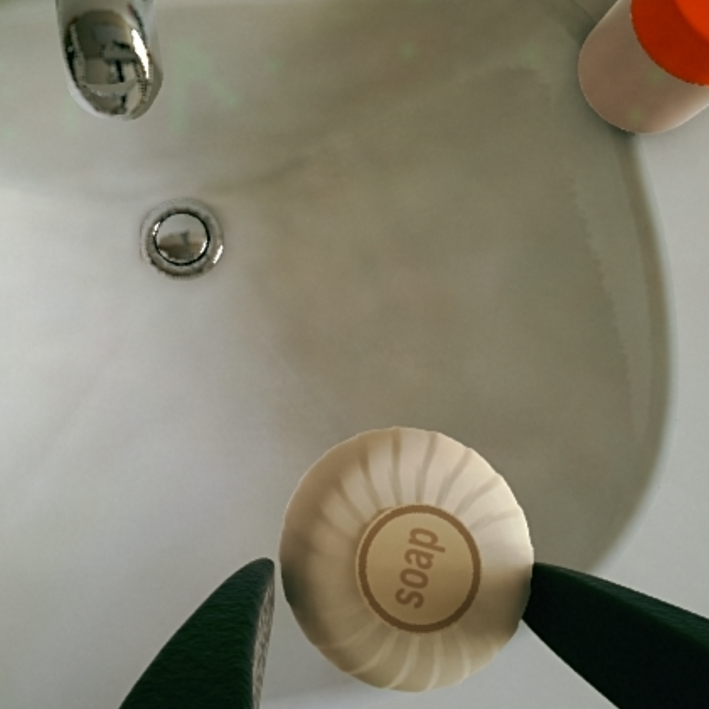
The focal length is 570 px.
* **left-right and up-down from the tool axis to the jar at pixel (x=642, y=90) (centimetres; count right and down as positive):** (11, -16)
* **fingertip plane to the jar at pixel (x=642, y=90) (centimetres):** 6
